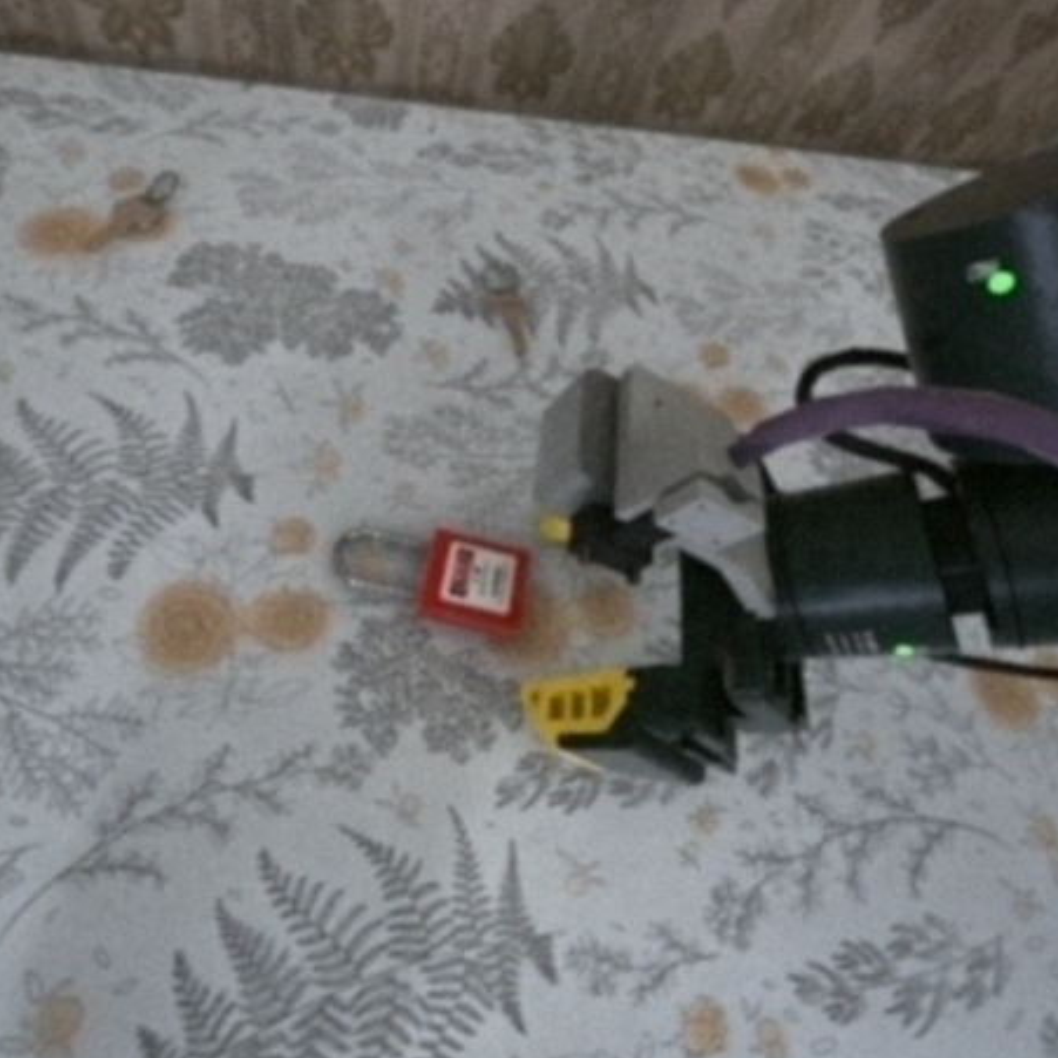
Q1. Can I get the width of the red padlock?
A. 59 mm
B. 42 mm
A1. B

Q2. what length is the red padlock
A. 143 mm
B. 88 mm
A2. B

